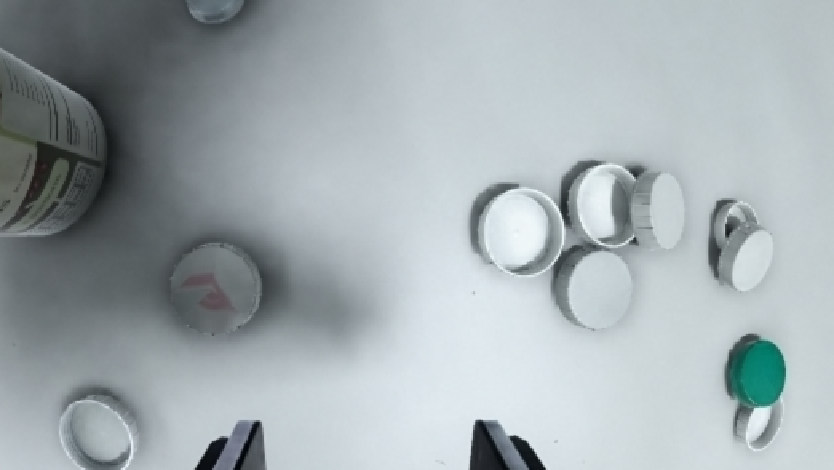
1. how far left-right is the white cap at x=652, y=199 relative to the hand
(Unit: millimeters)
135 mm right or so.
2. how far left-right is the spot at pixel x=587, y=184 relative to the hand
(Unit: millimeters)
110 mm right or so.
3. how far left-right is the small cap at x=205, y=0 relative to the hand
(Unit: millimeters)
72 mm left or so.
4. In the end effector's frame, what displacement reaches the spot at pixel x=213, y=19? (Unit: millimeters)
It's 69 mm left, 159 mm up and 83 mm forward in the gripper's frame.
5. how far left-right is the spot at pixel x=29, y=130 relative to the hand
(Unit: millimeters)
114 mm left or so.
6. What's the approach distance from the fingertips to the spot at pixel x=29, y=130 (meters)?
Approx. 0.010 m.
